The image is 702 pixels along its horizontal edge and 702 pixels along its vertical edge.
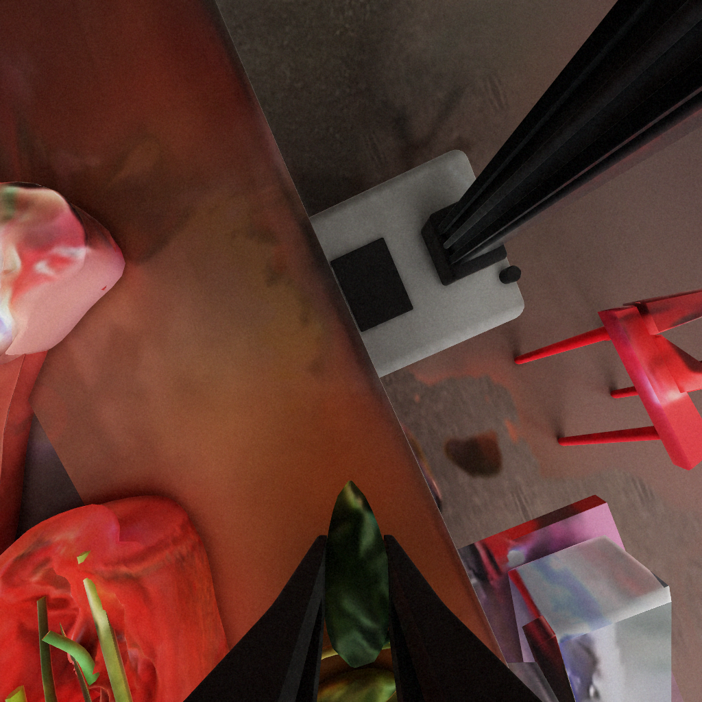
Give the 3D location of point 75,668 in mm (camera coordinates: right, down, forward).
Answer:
(-125, 144, 109)

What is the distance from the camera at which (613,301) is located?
81.5 cm

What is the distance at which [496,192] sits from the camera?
0.331m

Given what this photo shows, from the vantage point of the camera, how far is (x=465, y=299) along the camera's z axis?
0.620 m

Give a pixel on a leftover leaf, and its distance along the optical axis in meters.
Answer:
(348, 613), 0.073 meters

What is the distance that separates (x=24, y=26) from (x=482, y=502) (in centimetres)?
122.6

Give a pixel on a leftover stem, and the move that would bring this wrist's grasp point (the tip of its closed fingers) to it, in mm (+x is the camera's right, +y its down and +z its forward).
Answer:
[115, 670], offset (-104, 70, 22)

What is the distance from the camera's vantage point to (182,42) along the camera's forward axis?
4.82 inches

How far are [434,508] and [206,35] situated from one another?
0.283 m

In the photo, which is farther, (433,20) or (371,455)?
(433,20)

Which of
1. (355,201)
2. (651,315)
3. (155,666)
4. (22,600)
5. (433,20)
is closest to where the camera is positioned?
(155,666)

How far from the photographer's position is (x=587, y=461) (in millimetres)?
857

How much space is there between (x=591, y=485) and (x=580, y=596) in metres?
0.812

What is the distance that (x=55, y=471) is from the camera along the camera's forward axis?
0.146 meters

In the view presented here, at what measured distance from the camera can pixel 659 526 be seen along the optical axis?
87.3 centimetres

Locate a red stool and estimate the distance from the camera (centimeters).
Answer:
(636, 330), 43.8 centimeters

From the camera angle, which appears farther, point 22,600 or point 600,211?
point 600,211

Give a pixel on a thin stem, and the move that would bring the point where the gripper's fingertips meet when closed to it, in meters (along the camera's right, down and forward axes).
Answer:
(44,626), offset (-0.147, 0.062, 0.031)

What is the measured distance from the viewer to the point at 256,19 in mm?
761

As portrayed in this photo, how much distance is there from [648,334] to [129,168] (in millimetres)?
736

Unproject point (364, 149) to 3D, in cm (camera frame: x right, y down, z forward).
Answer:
(4.4, -66.7, 78.7)
